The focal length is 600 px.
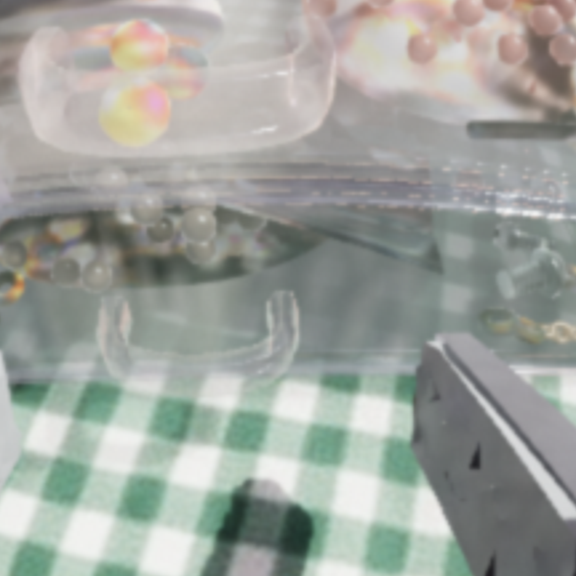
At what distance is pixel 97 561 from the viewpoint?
0.09 metres

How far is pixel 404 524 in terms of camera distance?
0.319 feet

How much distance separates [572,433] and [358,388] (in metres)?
0.07

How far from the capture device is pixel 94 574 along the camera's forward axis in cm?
8.7

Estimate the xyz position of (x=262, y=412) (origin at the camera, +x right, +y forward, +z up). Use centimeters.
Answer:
(-0.5, 10.9, -2.3)

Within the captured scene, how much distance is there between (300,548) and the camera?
3.67 inches

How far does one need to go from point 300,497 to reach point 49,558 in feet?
0.15

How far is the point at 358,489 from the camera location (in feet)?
0.33

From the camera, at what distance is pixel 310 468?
4.05 inches

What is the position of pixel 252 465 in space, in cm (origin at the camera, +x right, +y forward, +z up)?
(-0.6, 10.2, -3.1)

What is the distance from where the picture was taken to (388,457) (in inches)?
4.15

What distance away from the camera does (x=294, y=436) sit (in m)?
0.11

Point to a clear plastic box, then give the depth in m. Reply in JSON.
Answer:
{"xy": [340, 84], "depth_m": 0.064}
